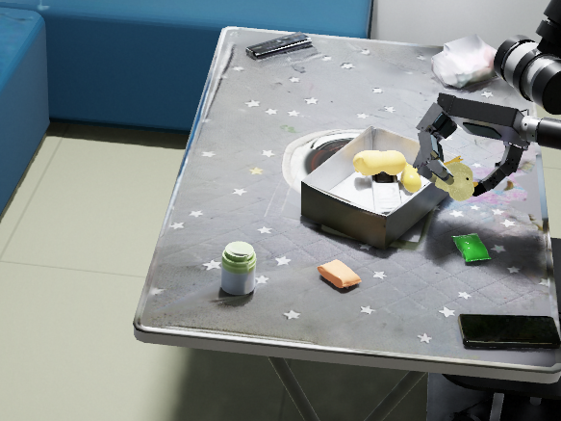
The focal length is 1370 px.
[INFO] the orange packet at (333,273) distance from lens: 7.5 ft.
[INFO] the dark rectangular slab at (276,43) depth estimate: 10.0 ft.
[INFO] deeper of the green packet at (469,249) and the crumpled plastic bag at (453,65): The crumpled plastic bag.
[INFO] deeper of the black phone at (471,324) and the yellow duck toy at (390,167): The yellow duck toy.
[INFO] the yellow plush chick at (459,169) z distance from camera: 7.8 ft.
